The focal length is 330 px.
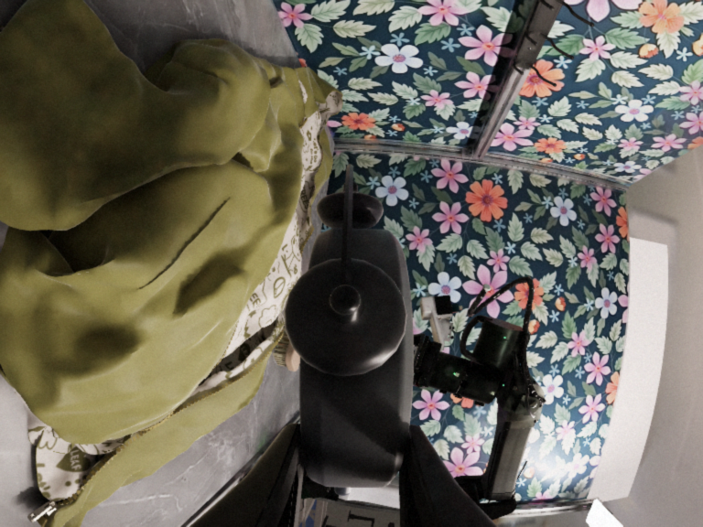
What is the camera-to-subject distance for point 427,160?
2.881 feet

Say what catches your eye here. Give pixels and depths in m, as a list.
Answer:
- round gray clock [341,323]: 0.067 m

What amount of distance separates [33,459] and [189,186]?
0.713 feet

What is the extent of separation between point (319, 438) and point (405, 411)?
24 millimetres

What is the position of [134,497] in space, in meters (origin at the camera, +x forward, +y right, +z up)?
(0.209, -0.206, -0.221)

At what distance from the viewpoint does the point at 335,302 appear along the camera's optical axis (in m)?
0.064

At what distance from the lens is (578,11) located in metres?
0.299

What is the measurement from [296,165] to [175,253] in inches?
8.04

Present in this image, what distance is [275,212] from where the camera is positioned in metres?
0.284

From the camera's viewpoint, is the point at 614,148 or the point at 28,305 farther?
the point at 614,148

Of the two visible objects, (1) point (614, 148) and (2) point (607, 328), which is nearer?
(1) point (614, 148)

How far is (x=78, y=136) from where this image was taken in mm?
105

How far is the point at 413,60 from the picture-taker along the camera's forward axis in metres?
0.528

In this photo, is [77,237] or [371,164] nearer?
[77,237]

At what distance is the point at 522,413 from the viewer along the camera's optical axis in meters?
0.400

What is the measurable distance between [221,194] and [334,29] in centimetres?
43.1

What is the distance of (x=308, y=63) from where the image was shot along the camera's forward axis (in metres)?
0.560

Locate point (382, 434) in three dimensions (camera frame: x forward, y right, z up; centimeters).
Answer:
(7.9, 0.8, -4.5)
